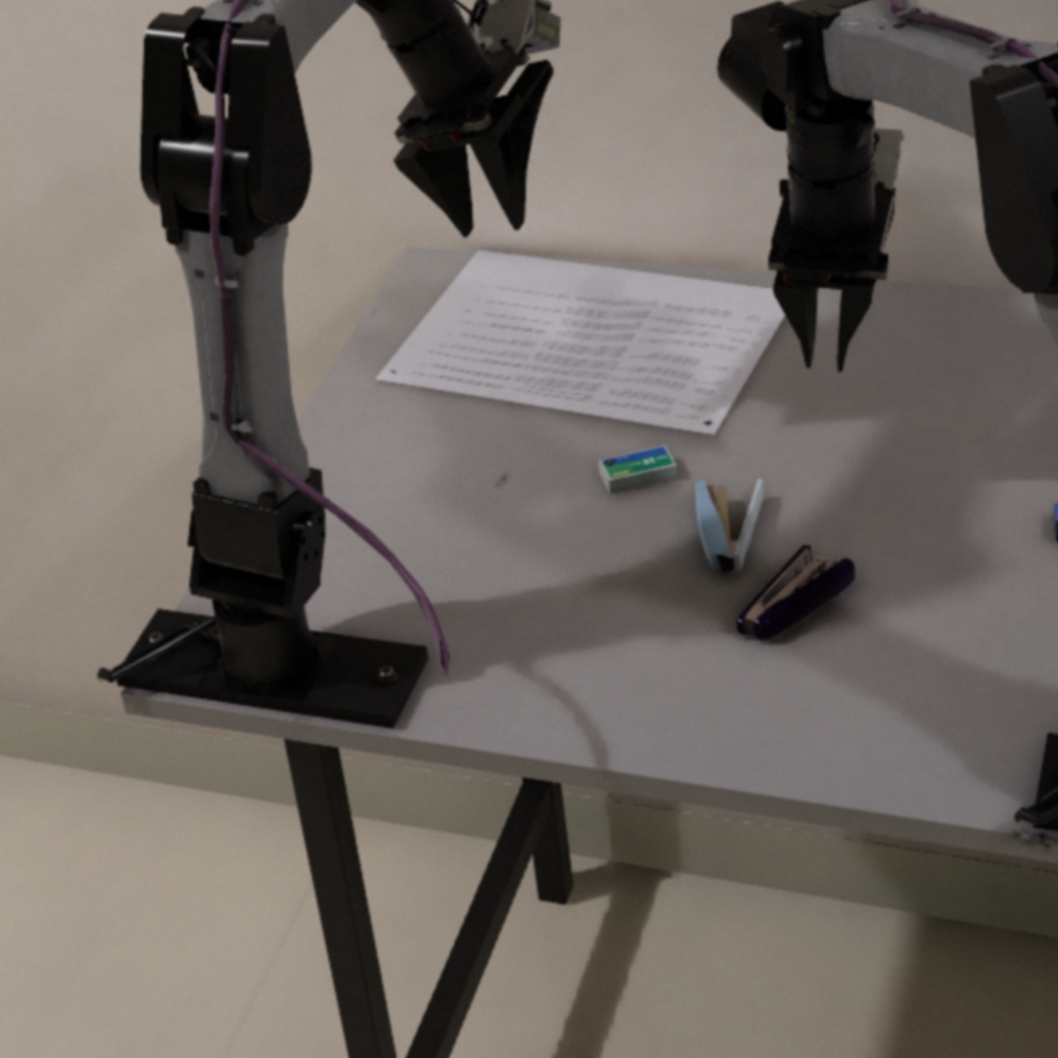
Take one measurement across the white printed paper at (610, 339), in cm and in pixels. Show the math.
Actual size ≈ 28.8 cm
Opposite edges: (430, 310), (756, 363)
Apparent size = √((756 − 430)² + (363 − 310)²) = 330 px
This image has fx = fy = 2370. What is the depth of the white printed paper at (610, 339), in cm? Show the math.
Depth = focal length × actual size / apparent size = 2370 × 28.8 / 330 = 206.8 cm
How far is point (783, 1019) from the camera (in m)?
2.256
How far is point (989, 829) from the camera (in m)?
1.436
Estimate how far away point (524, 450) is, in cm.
184.0
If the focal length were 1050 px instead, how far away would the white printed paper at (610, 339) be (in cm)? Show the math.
Depth = focal length × actual size / apparent size = 1050 × 28.8 / 330 = 91.6 cm
